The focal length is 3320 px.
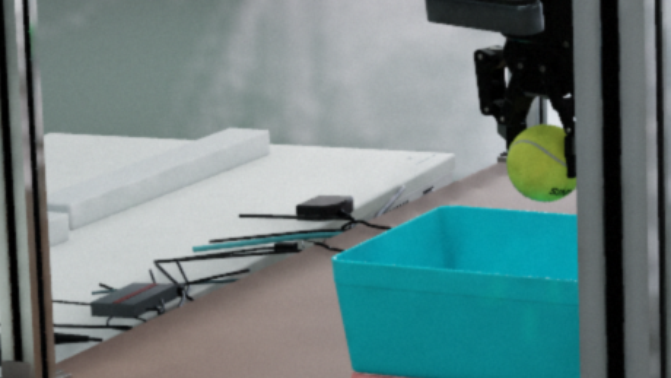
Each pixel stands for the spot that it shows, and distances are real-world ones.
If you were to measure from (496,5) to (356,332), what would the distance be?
333 mm

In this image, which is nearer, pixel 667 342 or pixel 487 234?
pixel 667 342

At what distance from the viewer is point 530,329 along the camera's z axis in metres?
2.839

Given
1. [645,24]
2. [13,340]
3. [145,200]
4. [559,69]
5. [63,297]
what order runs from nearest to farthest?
[645,24], [559,69], [13,340], [63,297], [145,200]

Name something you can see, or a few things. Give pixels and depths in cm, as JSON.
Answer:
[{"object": "long white bar", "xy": [207, 164], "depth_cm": 434.7}, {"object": "blue bin", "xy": [397, 285], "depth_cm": 288.6}, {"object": "tennis ball", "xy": [530, 168], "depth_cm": 287.2}]

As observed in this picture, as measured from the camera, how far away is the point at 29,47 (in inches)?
128.54

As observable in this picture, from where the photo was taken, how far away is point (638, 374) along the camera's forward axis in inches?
66.20

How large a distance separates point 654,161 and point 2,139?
5.524ft

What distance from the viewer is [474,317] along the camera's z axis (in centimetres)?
286.1

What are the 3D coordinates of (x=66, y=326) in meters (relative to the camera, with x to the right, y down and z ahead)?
(-0.290, 0.148, 3.578)

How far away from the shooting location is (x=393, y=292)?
9.484ft

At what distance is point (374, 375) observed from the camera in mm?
2925

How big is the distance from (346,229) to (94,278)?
351 mm

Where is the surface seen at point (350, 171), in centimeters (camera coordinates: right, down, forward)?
(2.0, -2.3, 436.5)

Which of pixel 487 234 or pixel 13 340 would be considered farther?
pixel 13 340

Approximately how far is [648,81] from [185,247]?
2.338 meters

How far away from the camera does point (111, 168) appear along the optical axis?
4439 mm

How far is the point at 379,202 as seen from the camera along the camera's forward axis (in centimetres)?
422.4
